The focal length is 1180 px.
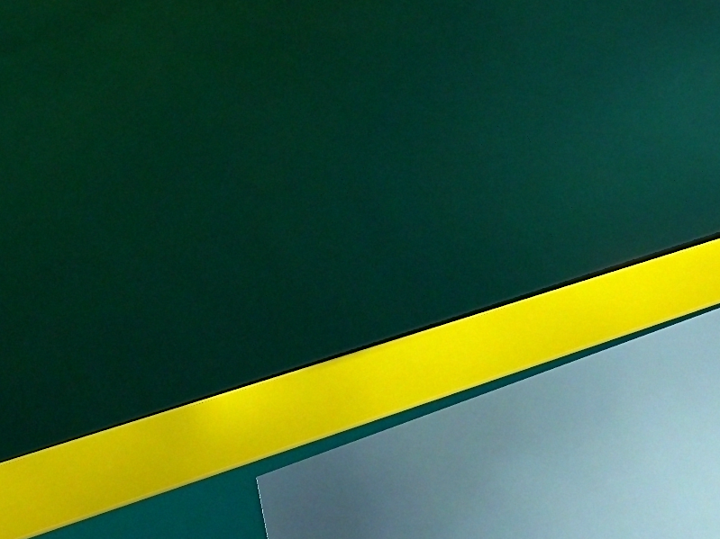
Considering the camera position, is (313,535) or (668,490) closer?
(313,535)

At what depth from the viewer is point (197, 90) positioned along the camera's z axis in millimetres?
577

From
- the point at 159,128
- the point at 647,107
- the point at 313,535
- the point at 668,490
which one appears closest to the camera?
the point at 313,535

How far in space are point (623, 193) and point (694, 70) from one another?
9.7cm

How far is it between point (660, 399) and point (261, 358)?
6.85 inches

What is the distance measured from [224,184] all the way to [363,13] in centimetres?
13.3

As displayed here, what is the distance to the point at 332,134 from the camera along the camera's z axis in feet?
1.886

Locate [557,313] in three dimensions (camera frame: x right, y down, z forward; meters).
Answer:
(0.088, 0.020, 0.531)

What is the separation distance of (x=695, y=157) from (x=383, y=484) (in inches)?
9.68

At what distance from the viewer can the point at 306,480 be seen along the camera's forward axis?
47.5 cm

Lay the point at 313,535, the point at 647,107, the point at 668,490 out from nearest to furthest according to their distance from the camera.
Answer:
the point at 313,535 → the point at 668,490 → the point at 647,107

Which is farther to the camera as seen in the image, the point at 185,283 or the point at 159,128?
the point at 159,128

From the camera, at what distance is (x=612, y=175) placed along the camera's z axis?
0.586m

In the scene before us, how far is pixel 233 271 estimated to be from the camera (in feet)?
1.732

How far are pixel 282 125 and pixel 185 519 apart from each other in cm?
20.5

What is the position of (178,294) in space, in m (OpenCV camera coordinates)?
(-0.080, 0.011, 0.518)

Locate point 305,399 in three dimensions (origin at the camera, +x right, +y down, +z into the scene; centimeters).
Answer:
(-2.3, 5.5, 49.3)

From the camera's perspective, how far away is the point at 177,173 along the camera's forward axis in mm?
551

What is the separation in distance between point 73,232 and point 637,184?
274 millimetres

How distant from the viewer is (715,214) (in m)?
0.582

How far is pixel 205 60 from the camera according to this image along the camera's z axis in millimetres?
588

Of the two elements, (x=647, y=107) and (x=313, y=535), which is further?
(x=647, y=107)

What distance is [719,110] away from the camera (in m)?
0.617
